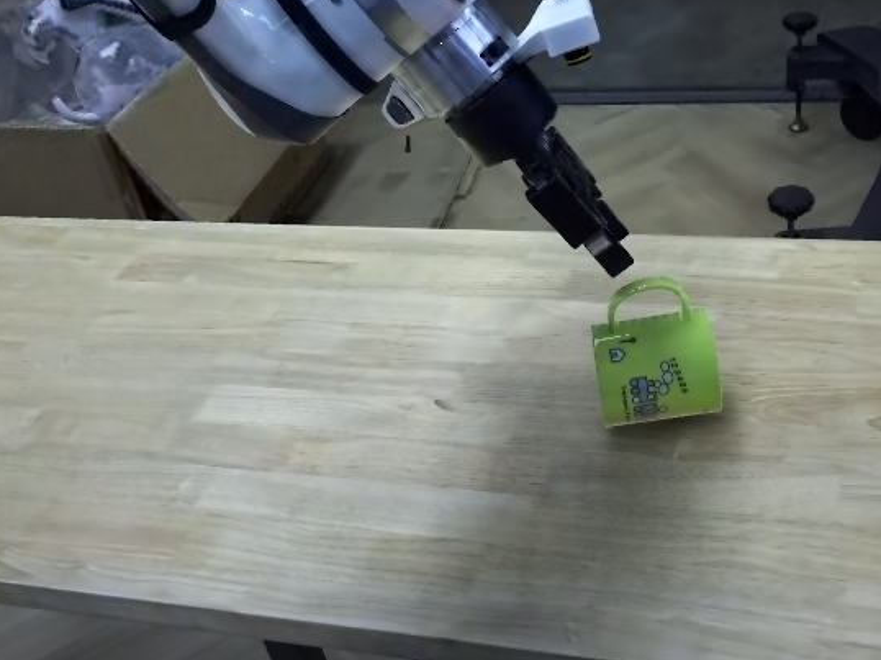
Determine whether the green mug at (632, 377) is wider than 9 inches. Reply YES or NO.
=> NO.
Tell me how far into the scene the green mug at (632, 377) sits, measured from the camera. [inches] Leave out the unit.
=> 35.5
